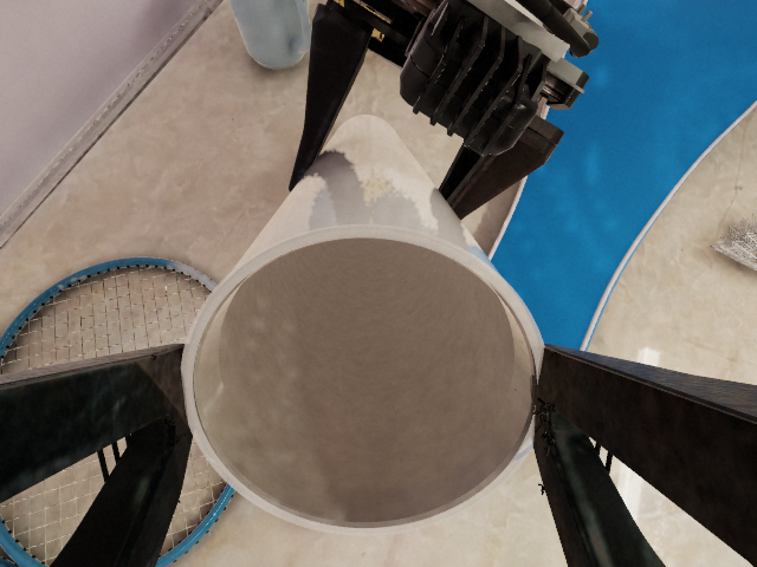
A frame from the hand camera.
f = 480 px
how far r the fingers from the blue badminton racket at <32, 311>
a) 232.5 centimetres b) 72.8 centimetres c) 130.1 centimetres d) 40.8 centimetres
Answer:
d
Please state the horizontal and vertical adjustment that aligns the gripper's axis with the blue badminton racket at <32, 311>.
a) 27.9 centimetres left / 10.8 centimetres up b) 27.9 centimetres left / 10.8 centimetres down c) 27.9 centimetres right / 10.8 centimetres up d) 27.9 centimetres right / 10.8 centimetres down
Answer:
b
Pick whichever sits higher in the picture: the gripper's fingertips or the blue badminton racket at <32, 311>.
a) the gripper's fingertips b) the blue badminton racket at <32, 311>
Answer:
b
